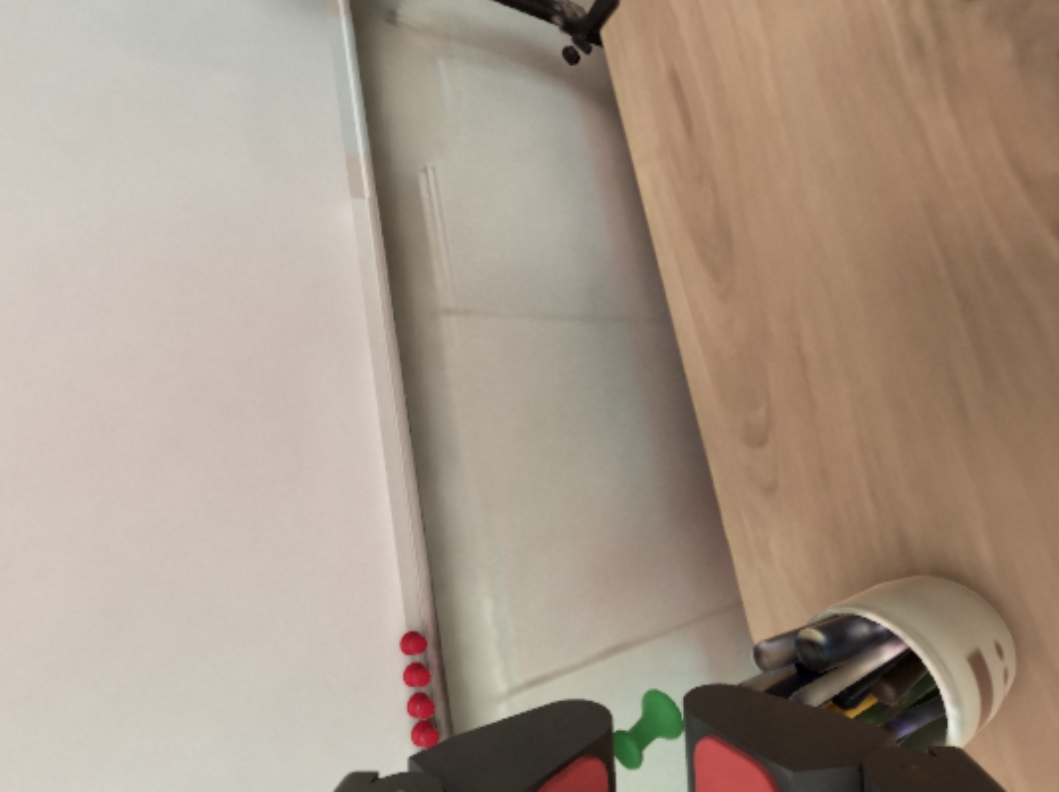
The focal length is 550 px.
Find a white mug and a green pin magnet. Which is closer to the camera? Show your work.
White mug: at (984, 667), depth ≈ 26.4 cm
Green pin magnet: at (654, 711), depth ≈ 17.0 cm
Compare the depths: 17.0 < 26.4
Answer: green pin magnet
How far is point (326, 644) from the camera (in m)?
0.354
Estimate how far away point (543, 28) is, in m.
0.678
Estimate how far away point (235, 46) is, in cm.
43.6
